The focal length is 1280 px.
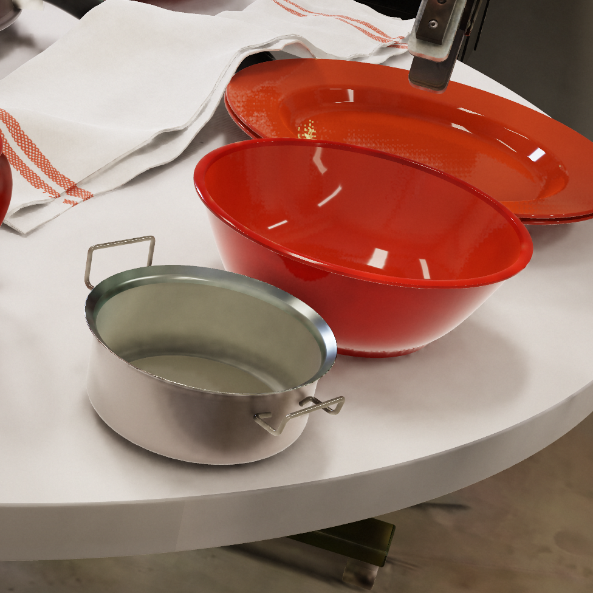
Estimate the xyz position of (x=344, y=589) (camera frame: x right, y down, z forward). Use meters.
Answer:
(0.060, 0.368, 1.599)

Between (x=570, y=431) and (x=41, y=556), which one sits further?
(x=570, y=431)

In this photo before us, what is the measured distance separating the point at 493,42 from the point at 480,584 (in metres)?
1.151

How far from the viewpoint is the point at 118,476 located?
1.527ft

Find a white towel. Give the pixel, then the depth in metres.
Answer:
(151,73), 0.850 metres

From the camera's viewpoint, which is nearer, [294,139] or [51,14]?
[294,139]

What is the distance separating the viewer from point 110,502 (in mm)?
451

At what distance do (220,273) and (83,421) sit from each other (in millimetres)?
93

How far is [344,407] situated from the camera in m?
0.542

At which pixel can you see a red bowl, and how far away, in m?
(402, 242), 0.665 m

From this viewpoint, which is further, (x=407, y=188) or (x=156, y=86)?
(x=156, y=86)

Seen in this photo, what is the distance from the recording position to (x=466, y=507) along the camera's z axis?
1.821 m

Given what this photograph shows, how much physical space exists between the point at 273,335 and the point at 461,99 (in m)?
0.414

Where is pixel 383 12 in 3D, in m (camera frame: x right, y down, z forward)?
(0.122, -0.402, 1.805)

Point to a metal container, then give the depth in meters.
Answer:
(249, 341), 0.551 meters

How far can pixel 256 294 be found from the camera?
0.542 metres

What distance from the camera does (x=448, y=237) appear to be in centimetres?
65.4

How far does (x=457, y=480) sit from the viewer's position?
54.5 cm

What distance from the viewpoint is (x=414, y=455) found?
0.520 metres

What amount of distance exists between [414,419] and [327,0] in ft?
2.277
